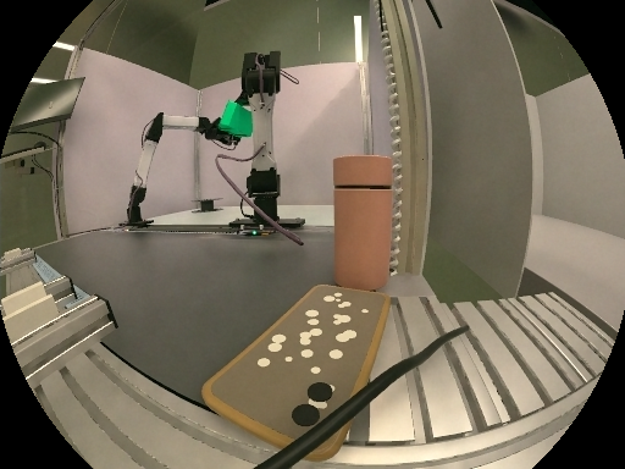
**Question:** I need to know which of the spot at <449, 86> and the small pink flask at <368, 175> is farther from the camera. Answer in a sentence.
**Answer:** Between the spot at <449, 86> and the small pink flask at <368, 175>, the greater distance from the camera belongs to the spot at <449, 86>.

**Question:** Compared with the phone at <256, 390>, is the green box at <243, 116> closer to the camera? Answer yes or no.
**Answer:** No.

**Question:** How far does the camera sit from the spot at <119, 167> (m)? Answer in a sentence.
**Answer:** The depth of the spot at <119, 167> is 0.81 metres.

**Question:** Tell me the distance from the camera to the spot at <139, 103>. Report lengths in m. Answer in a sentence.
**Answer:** The estimated depth of the spot at <139, 103> from the camera is 0.85 metres.

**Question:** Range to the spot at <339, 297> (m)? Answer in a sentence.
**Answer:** The depth of the spot at <339, 297> is 0.18 metres.

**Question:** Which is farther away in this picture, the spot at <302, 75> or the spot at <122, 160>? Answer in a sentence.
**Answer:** Of the two, the spot at <302, 75> and the spot at <122, 160>, the farther is the spot at <302, 75>.

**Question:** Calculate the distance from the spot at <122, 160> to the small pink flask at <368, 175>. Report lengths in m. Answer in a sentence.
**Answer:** The straight-line distance between the spot at <122, 160> and the small pink flask at <368, 175> is 1.29 metres.

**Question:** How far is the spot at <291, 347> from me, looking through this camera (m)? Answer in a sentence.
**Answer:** The spot at <291, 347> sits 0.12 metres from the camera.

